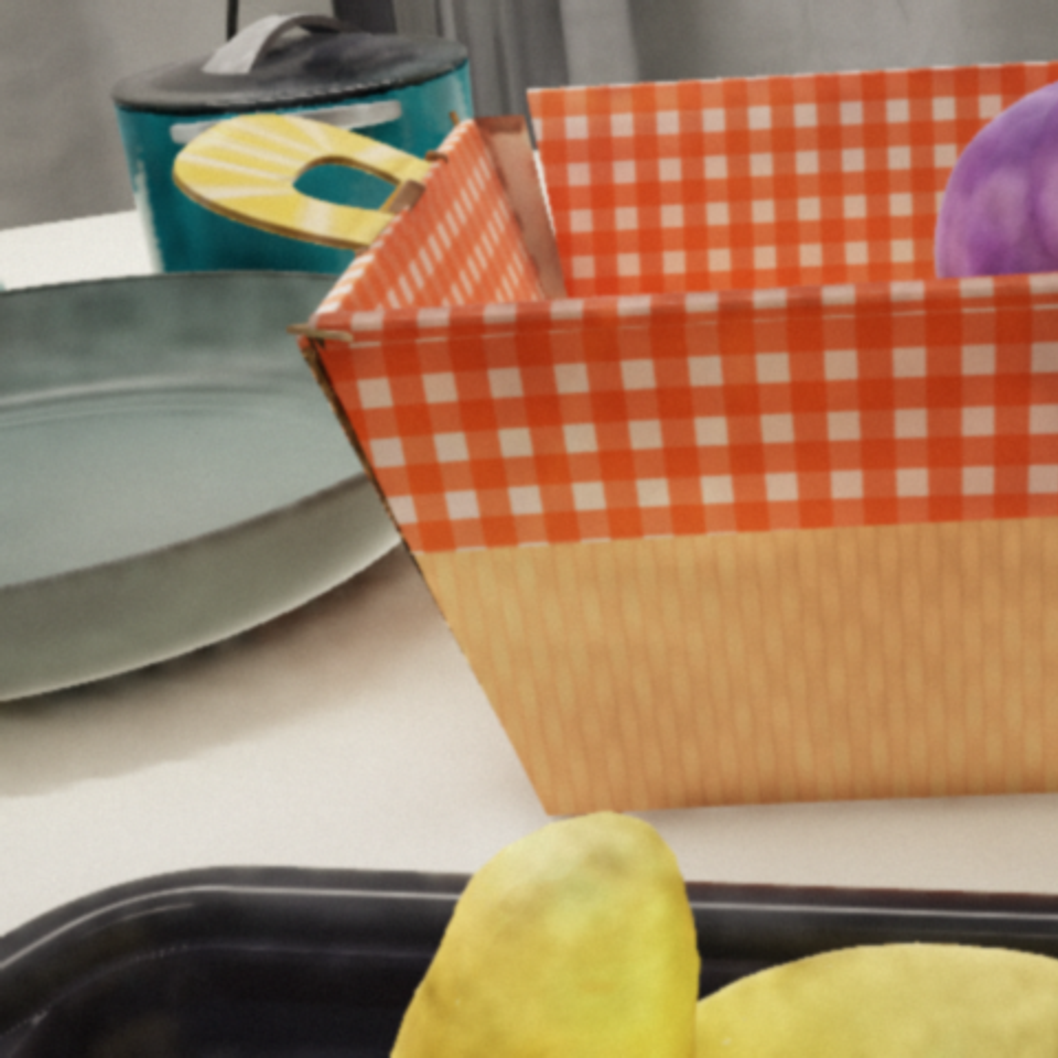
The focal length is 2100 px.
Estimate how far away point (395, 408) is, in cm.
33.6
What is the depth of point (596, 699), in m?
0.366
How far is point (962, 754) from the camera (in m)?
0.370
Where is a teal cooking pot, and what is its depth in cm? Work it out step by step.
Location: (351, 62)
Edge pixels: (114, 82), (456, 40)
Apparent span = √((456 − 114)² + (82 − 40)²) = 345 px
Real span ≈ 11.0 cm
Distance from the camera = focal length × real span ÷ apparent span = 2100 × 11.0 ÷ 345 = 67.0 cm
